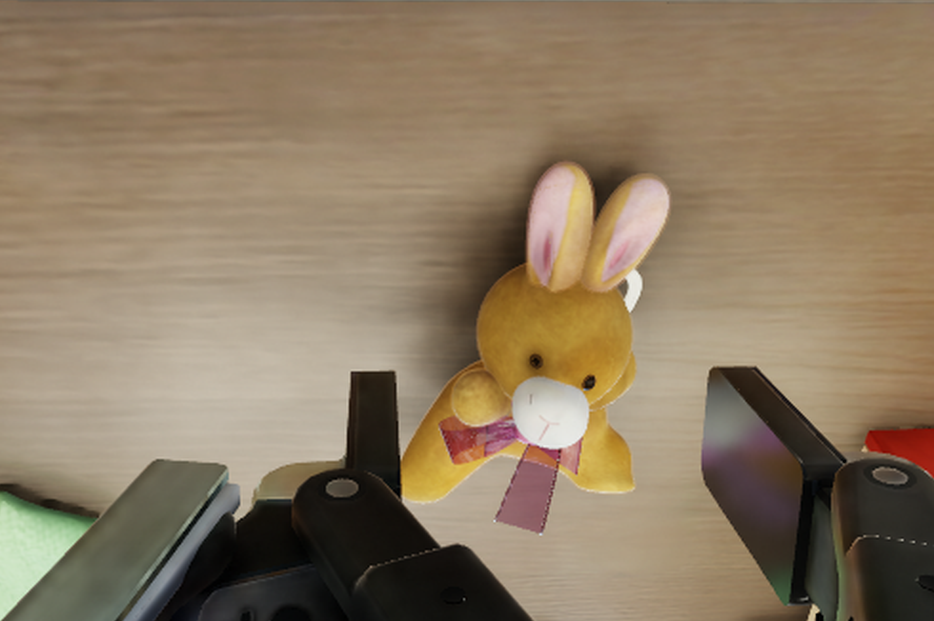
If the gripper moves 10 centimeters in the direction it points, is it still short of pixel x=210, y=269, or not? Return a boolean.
False
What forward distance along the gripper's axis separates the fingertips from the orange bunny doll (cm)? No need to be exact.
3 centimeters
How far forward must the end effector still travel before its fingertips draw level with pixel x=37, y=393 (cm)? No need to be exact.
8 centimeters
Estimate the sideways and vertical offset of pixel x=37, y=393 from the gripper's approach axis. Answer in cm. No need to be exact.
Left: 11 centimeters; down: 3 centimeters
